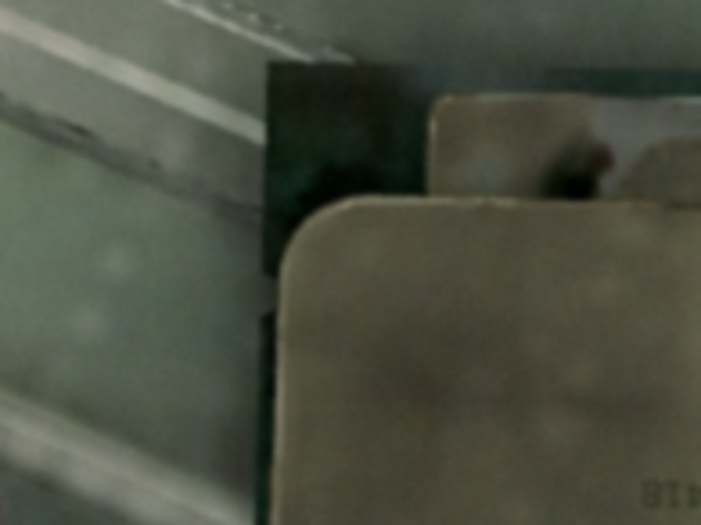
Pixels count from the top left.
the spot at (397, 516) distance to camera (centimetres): 12.4
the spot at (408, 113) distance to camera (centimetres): 12.9
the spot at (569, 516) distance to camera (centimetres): 12.3
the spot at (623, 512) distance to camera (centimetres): 12.3
